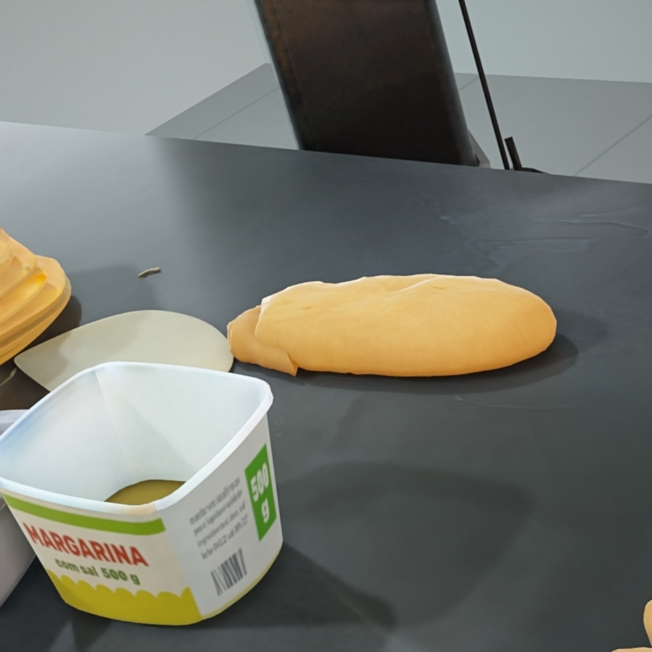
Prompt: Determine the additional camera distance of the elongated loaf located at 446,343 over point 566,588.
1) 10.0 cm
2) 15.2 cm
Response: 2) 15.2 cm

Prompt: Compute the depth difference, point 359,193 minus the white margarine tub located at 104,521.
1) 27.7 cm
2) 39.5 cm
Response: 2) 39.5 cm

Prompt: What's the distance from my viewpoint to point 337,354?
1) 81.0 cm
2) 161.1 cm
Response: 1) 81.0 cm

